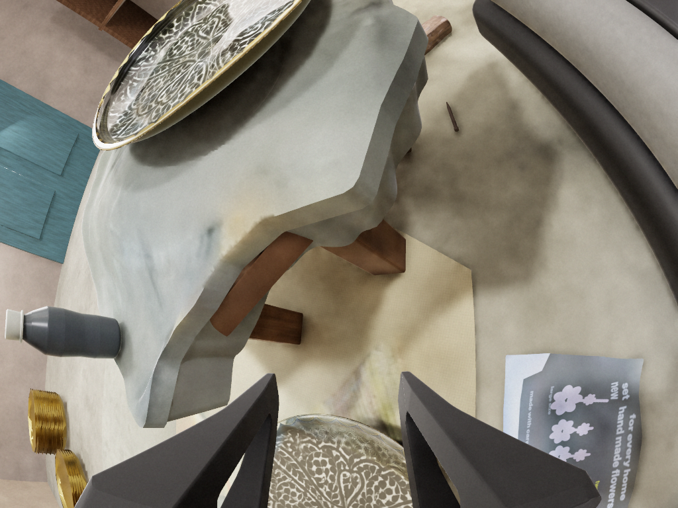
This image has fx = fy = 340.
Relative to my fingers, the small dark bottle at (49, 339) is on my left.
Relative to the gripper's fingertips, the low wooden bench at (279, 250) is positioned 3.9 cm to the left, 0.8 cm up and 12.6 cm forward.
The arm's lateral step to align the jaws with the surface at (488, 341) is 14.9 cm to the right.
Relative to the jaws, the side-to-side position of the surface at (622, 151) is 21.4 cm to the right.
Relative to my fingers, the surface at (649, 434) is on my right.
